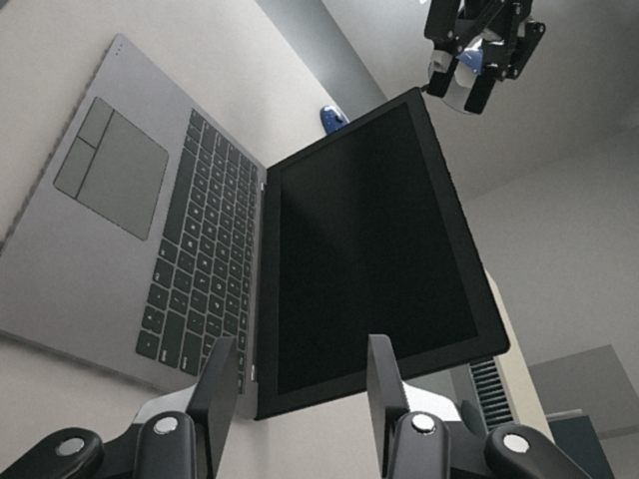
**Question:** Is the gray notebook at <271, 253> less than 590 millimeters from the gripper's fingertips? Write 1 for yes and 0 for no.
**Answer:** 1

**Question:** Pixel <407, 276> within 300 millimeters of the fingers' ends? Write 1 for yes and 0 for no.
**Answer:** 1

**Question:** How far in the gripper's pointing direction does pixel <107, 272> lie beyond the fingertips in millimeters?
**Answer:** 143 millimeters

**Question:** I need to line up with pixel <107, 272>. How far sideways in millimeters?
**Answer:** Left: 135 millimeters

